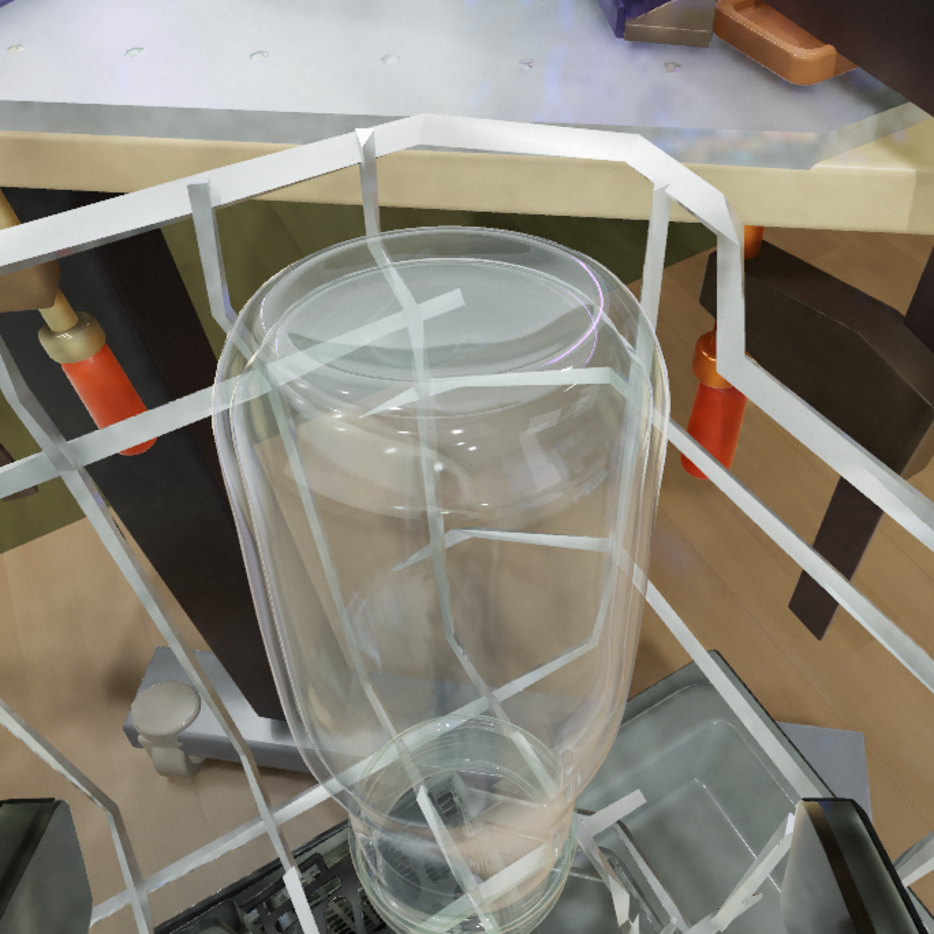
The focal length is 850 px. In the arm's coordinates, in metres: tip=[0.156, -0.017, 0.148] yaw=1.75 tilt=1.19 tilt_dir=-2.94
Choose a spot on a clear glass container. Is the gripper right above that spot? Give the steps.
Clear glass container: pixel (422, 682)
Where the gripper would land: (483, 920)
Error right in the image ~ -0.004 m
Error up in the image ~ 0.015 m
Image right, in the arm's axes = (cos(yaw), sin(yaw)) = (cos(1.75), sin(1.75)) = (-0.178, 0.984)
Image up, in the arm's axes = (-sin(yaw), cos(yaw)) = (-0.984, -0.178)
Move = error right * image right + error up * image up = -0.004 * (-0.178, 0.984) + 0.015 * (-0.984, -0.178) = (-0.014, -0.007) m
Goal = tip + move = (0.156, -0.017) + (-0.014, -0.007) = (0.142, -0.024) m
Distance to move = sqrt((-0.014)**2 + (-0.007)**2) = 0.016 m
Lined up (within 0.02 m)? 0.016 < 0.02, so yes
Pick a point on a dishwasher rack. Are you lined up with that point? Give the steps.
Dishwasher rack: pixel (656, 922)
Where the gripper would land: (483, 920)
Error right in the image ~ 0.072 m
Error up in the image ~ 0.043 m
Image right, in the arm's axes = (cos(yaw), sin(yaw)) = (cos(1.75), sin(1.75)) = (-0.178, 0.984)
Image up, in the arm's axes = (-sin(yaw), cos(yaw)) = (-0.984, -0.178)
Move = error right * image right + error up * image up = 0.072 * (-0.178, 0.984) + 0.043 * (-0.984, -0.178) = (-0.055, 0.063) m
Goal = tip + move = (0.156, -0.017) + (-0.055, 0.063) = (0.101, 0.046) m
Distance to move = sqrt((-0.055)**2 + 0.063**2) = 0.084 m
Lined up (within 0.02 m)? 0.084 >= 0.02, so no
